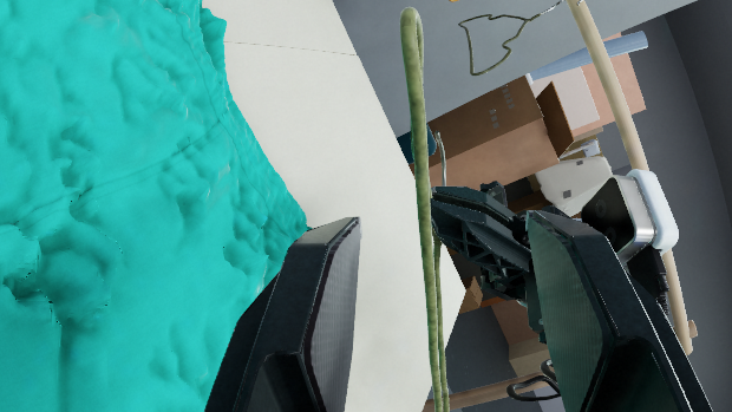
The gap between the jaw tips and the olive hanger near (416, 56) is about 0.042 m.
The spot at pixel (119, 266) lies roughly 0.168 m from the fingertips.
Seen from the wrist camera, the spot at pixel (156, 164) is offset from the fingertips by 0.163 m to the left.
Along the tool axis, the spot at pixel (156, 164) sits beyond the tool tip by 0.121 m.
